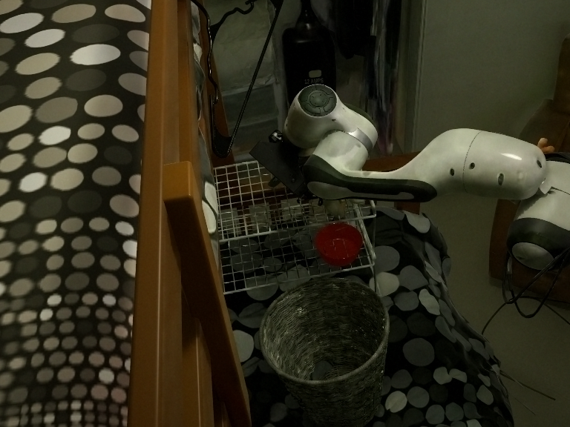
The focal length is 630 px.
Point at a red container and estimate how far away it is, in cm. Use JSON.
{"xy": [337, 236], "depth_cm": 163.8}
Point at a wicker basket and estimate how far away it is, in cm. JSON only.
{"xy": [324, 399], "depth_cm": 127.9}
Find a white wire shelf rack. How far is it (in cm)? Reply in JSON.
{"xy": [366, 240], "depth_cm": 160.7}
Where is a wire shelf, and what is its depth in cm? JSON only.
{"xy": [372, 205], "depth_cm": 146.3}
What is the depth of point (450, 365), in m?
1.561
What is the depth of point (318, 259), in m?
1.783
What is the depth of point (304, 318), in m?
1.463
